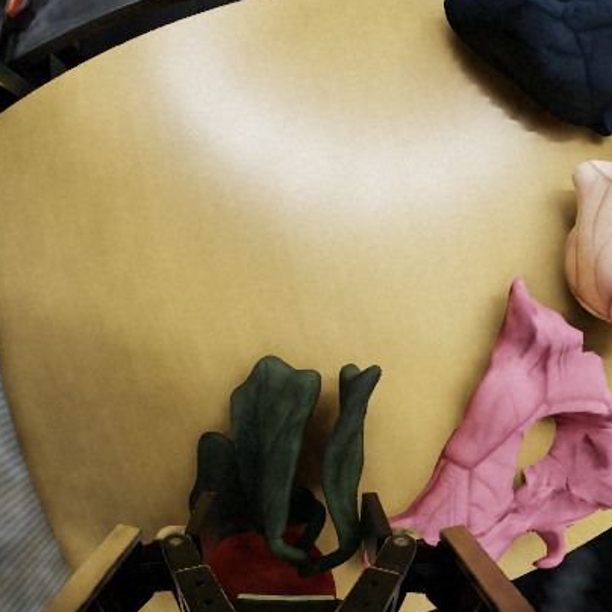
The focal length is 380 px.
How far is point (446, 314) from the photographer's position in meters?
0.20

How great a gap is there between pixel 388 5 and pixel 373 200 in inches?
5.72

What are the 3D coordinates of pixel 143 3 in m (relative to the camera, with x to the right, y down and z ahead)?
(-0.109, -0.210, 0.188)

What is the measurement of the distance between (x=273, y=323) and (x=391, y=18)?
212 millimetres

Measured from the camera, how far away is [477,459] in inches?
7.31

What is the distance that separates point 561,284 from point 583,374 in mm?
64

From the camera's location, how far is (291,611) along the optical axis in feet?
0.28

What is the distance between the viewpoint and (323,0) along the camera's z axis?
7.75 inches

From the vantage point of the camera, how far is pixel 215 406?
20.8 centimetres

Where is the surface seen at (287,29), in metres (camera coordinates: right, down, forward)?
(-0.011, -0.176, 0.198)

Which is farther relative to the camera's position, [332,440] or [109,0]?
[109,0]

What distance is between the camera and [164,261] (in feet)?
0.67

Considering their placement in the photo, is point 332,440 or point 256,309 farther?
point 256,309

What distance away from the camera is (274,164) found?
0.20 m

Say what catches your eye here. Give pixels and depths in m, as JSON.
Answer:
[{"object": "pink cloth", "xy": [550, 384], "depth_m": 0.176}, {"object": "red toy radish", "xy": [256, 452], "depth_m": 0.168}, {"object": "dark navy cloth", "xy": [564, 28], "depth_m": 0.133}]

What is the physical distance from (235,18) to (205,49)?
30 millimetres

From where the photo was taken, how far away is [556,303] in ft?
0.67
